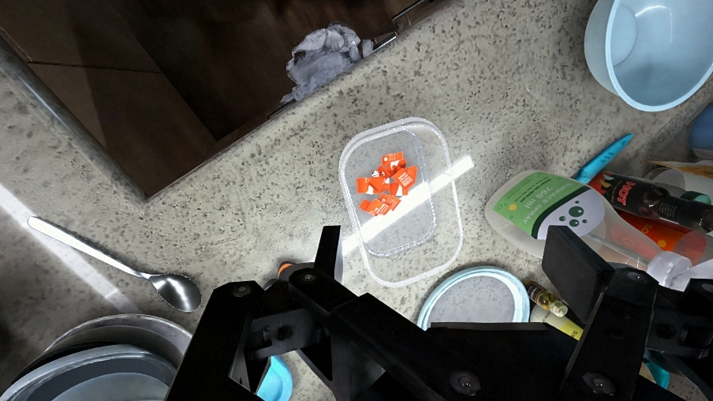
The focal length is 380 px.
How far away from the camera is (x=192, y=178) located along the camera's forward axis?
43.0cm

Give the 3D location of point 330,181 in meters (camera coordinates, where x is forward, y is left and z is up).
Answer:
(0.464, 0.030, 0.023)

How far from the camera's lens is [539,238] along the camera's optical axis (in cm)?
41.7

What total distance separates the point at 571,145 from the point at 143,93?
78.1 centimetres

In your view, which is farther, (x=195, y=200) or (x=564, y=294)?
(x=195, y=200)

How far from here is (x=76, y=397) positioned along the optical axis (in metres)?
0.347

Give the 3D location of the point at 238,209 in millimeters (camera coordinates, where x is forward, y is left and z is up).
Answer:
(449, 137, -11)

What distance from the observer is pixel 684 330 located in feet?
0.350

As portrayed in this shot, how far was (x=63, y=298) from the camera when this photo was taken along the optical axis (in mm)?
434

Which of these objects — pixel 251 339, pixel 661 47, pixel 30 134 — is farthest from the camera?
pixel 661 47

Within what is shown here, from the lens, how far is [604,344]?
0.080m

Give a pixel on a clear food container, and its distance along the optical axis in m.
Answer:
(404, 245), 0.509 m

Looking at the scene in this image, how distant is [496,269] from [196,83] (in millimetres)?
1041

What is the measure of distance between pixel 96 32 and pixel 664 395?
94.3cm

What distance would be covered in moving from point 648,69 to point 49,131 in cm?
71.3

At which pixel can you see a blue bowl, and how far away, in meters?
(660, 50), 0.491 meters

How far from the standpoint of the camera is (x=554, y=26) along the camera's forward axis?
47.2cm

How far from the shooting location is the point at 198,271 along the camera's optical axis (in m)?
0.459

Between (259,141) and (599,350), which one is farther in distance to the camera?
(259,141)
